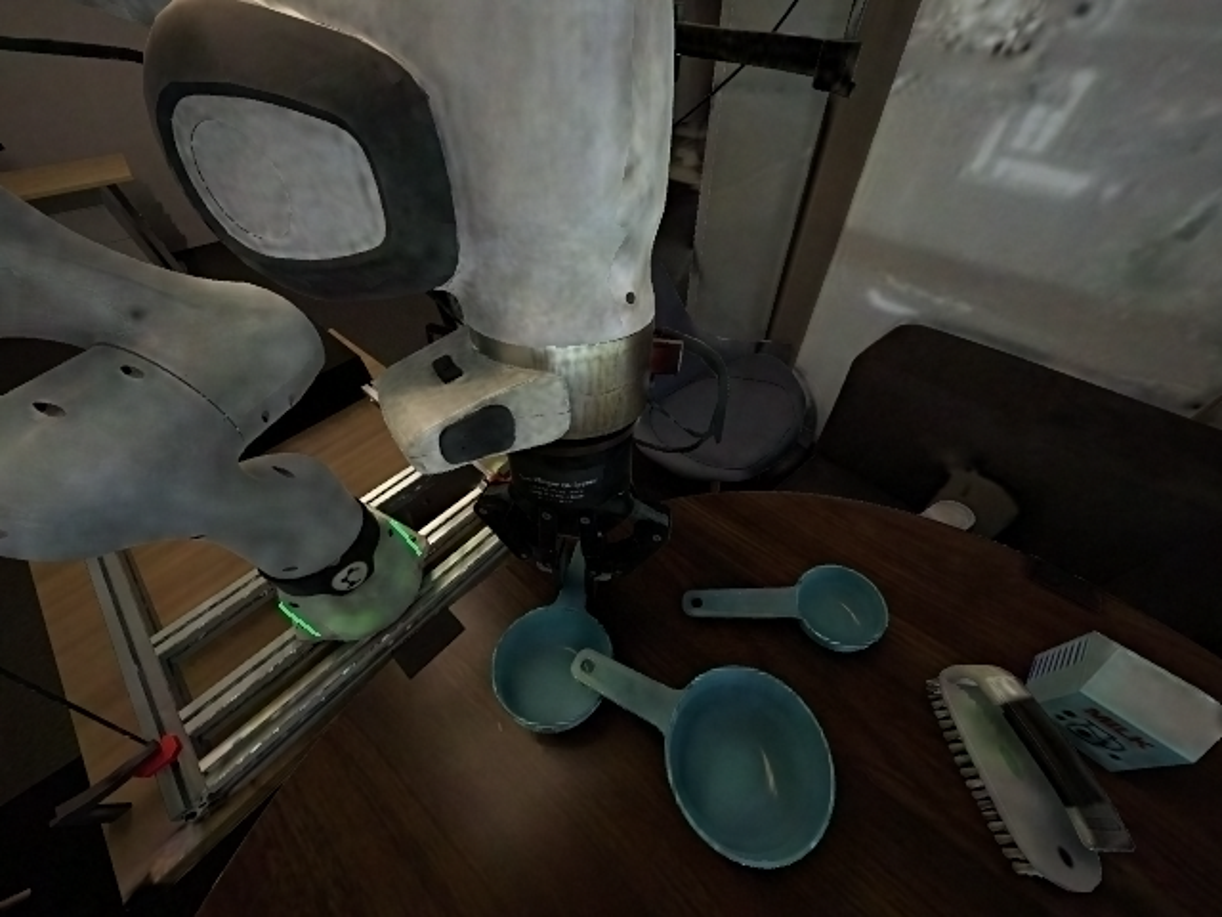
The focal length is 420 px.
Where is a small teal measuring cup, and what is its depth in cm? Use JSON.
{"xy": [858, 619], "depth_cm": 32.6}
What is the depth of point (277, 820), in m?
0.26
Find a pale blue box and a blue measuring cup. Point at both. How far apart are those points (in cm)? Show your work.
Pale blue box: at (1140, 723), depth ≈ 23.9 cm
Blue measuring cup: at (743, 736), depth ≈ 28.4 cm
Gap across the image ≈ 21.4 cm
Depth gap = 28.4 − 23.9 = 4.5 cm
Distance = √(gap across the image² + depth gap²) = √(21.4² + 4.5²) = 21.9 cm
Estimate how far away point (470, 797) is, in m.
0.27
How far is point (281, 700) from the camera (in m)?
0.49
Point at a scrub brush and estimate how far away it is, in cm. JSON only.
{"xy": [1064, 843], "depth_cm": 22.7}
